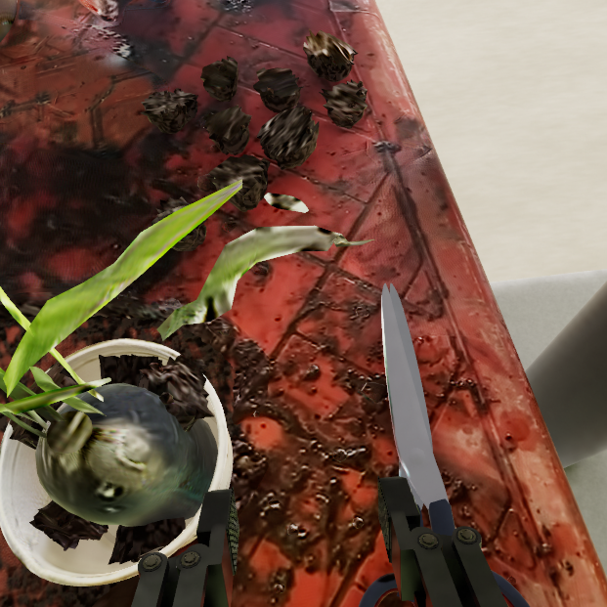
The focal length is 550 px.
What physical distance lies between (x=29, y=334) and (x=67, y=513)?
11.4 cm

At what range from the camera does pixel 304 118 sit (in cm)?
35.4

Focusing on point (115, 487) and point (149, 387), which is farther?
point (149, 387)

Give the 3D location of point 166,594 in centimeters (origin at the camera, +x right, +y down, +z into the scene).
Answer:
(-3.5, 7.5, 14.1)

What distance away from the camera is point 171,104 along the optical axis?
0.375 metres

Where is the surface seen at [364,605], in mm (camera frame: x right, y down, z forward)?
(27, 137, 249)

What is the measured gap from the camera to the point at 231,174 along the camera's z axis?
0.341m

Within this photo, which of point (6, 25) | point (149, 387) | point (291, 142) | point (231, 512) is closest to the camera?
point (231, 512)

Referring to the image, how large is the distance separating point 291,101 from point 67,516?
0.286 m

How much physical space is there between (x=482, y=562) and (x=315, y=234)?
0.122 metres

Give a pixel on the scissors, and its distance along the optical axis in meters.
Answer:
(396,328), 0.309 meters

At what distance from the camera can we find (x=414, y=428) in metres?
0.283

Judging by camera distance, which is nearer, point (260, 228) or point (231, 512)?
point (231, 512)

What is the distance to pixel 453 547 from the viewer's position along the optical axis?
14.4 centimetres

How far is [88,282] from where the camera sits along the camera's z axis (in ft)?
0.498

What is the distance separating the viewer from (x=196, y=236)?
1.096 ft

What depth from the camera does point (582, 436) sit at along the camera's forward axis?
582 mm
